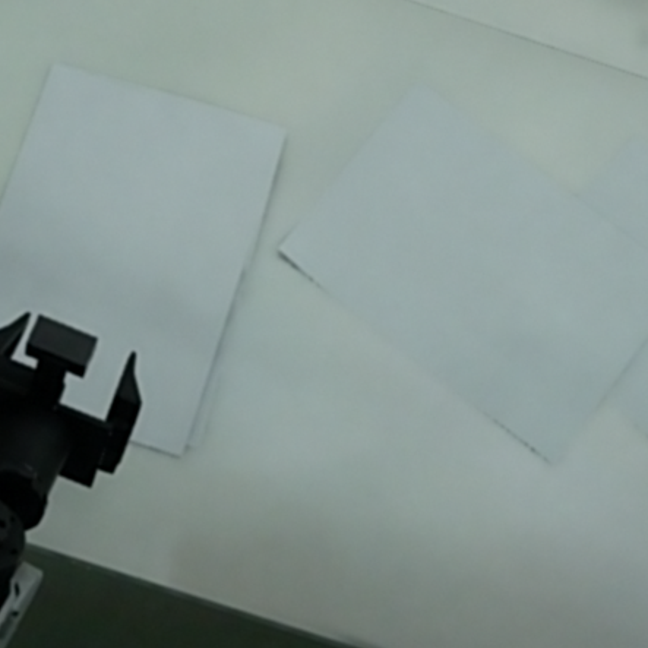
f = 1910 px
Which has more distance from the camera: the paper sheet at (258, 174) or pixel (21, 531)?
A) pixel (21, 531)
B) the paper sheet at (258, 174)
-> B)
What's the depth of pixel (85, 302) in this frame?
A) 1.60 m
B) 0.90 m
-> A)
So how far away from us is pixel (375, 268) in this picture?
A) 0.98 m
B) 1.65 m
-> B)
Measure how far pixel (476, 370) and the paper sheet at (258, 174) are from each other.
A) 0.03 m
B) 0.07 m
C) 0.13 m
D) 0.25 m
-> D)
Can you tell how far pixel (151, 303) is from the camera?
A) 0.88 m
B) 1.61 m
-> B)
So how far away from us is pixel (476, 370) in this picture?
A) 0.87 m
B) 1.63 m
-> B)
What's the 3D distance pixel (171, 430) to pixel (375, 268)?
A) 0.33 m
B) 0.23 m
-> B)
